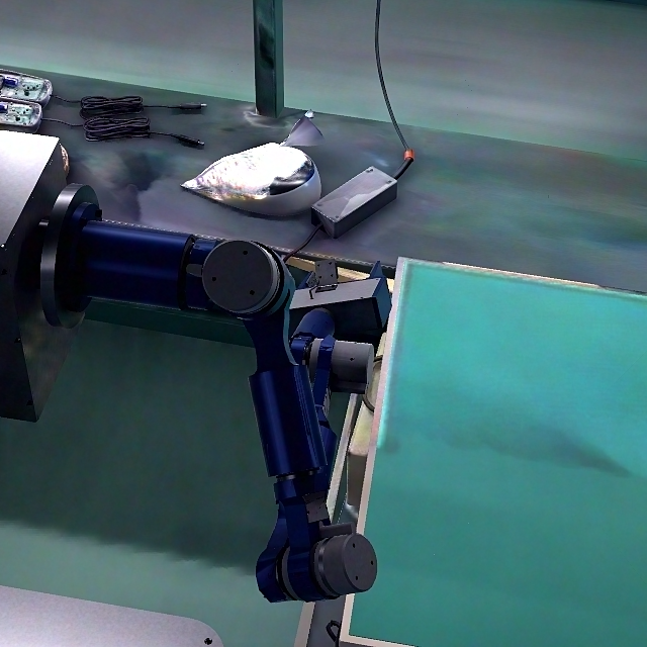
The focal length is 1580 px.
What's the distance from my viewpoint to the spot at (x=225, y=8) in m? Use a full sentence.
The spot at (x=225, y=8) is at a depth of 3.09m.

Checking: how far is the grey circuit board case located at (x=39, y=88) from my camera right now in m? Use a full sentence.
The camera is separated from the grey circuit board case located at (x=39, y=88) by 2.84m.

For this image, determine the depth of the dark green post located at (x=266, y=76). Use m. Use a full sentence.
The dark green post located at (x=266, y=76) has a depth from the camera of 2.76m.

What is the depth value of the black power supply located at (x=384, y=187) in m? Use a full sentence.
The distance between the lens and the black power supply located at (x=384, y=187) is 2.62m.

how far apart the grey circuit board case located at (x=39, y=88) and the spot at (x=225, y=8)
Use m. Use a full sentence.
The segment joining the grey circuit board case located at (x=39, y=88) and the spot at (x=225, y=8) has a length of 0.44m.

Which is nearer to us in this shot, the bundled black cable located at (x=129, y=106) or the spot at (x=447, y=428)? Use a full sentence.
Checking the bundled black cable located at (x=129, y=106) against the spot at (x=447, y=428), the one with less depth is the spot at (x=447, y=428).

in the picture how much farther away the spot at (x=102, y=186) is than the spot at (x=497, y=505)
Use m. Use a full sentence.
Compared with the spot at (x=497, y=505), the spot at (x=102, y=186) is farther from the lens by 0.55m.

